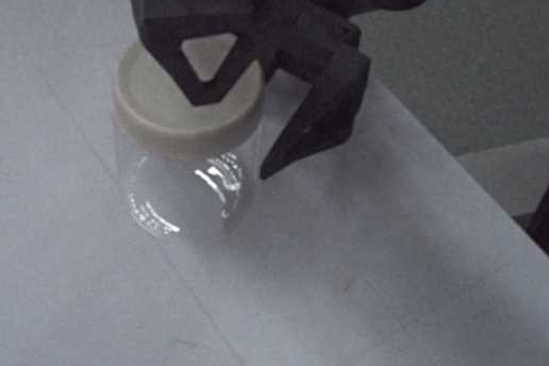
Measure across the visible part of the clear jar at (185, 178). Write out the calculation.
Physical size ≈ 7.9 cm
Opposite edges: (118, 178), (256, 180)
Size in the image = √((256 − 118)² + (180 − 178)²) = 138 px
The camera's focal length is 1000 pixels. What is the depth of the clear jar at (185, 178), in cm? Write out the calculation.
Depth = focal length × physical size / size in the image = 1000 × 7.9 / 138 = 57.2 cm
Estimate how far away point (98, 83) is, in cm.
66.3
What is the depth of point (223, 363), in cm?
55.1
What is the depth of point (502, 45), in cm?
163.3
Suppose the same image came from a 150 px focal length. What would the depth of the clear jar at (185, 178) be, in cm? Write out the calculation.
Depth = focal length × physical size / size in the image = 150 × 7.9 / 138 = 8.6 cm
